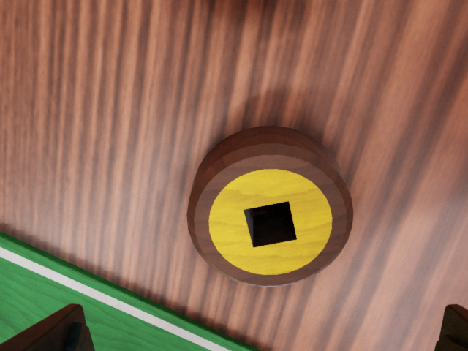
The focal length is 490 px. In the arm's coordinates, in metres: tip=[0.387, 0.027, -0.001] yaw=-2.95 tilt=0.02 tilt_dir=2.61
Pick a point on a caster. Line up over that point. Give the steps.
Caster: pixel (295, 164)
Where the gripper would land: (259, 198)
Gap right in the image ≈ 0.010 m
Gap up in the image ≈ 0.022 m
Image right, in the arm's axes = (cos(yaw), sin(yaw)) = (cos(-2.95), sin(-2.95)) = (-0.982, -0.190)
Image up, in the arm's axes = (-sin(yaw), cos(yaw)) = (0.190, -0.982)
Move = gap right × image right + gap up × image up = 0.010 × (-0.982, -0.190) + 0.022 × (0.190, -0.982) = (-0.006, -0.024) m
Target = tip + move = (0.387, 0.027) + (-0.006, -0.024) = (0.381, 0.003) m
Distance to move = √((-0.006)² + (-0.024)²) = 0.025 m
Lined up before moving (within 0.02 m)? 0.025 ≥ 0.02, so no
